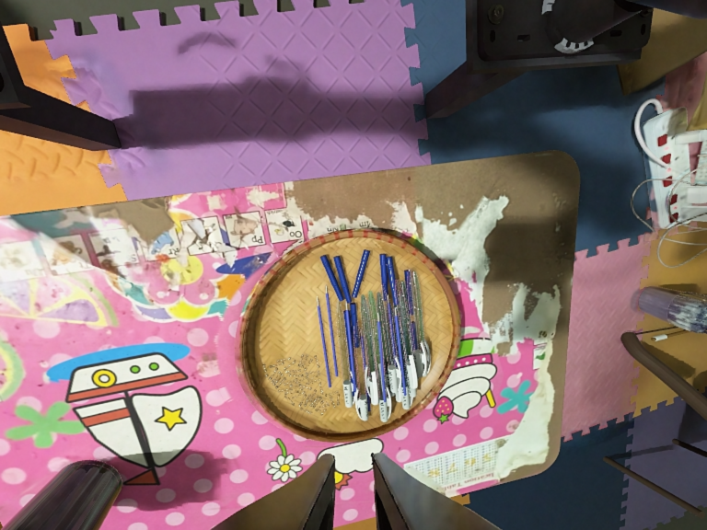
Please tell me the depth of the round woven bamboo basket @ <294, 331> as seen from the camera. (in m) The round woven bamboo basket @ <294, 331> is at a depth of 0.322 meters.
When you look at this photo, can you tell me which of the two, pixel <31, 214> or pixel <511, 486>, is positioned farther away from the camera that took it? Out of pixel <31, 214> and pixel <511, 486>, the one further from the camera is pixel <511, 486>.
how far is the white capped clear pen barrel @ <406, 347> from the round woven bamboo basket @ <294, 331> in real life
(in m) Straight-line distance, the round woven bamboo basket @ <294, 331> to the white capped clear pen barrel @ <406, 347>: 0.133 meters.
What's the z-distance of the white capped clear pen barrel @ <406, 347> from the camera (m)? The white capped clear pen barrel @ <406, 347> has a depth from the camera of 0.324 meters.
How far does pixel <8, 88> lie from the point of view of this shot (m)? The scene depth at pixel <8, 88> is 0.226 meters.
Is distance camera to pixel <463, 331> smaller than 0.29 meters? no
